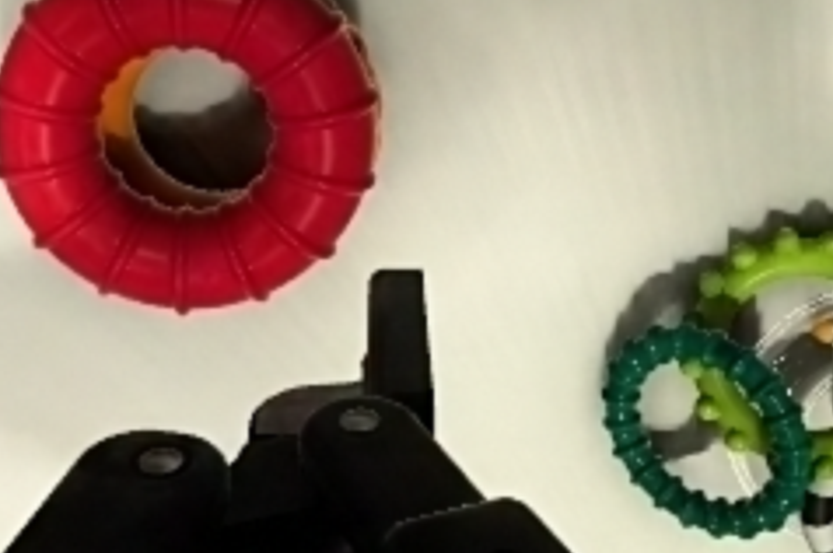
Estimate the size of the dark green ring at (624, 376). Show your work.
Actual size ~ 6.2 cm
Opposite edges: (623, 345), (792, 513)
Apparent size = sqrt((792 - 623)**2 + (513 - 345)**2) = 238 px
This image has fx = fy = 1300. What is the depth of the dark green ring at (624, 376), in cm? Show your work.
Distance = focal length * actual size / apparent size = 1300 * 6.2 / 238 = 33.9 cm
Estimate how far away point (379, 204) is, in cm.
36.7
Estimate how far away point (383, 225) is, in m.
0.369
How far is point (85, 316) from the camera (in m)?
0.379
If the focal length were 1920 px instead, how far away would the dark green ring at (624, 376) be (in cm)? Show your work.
Distance = focal length * actual size / apparent size = 1920 * 6.2 / 238 = 50.0 cm
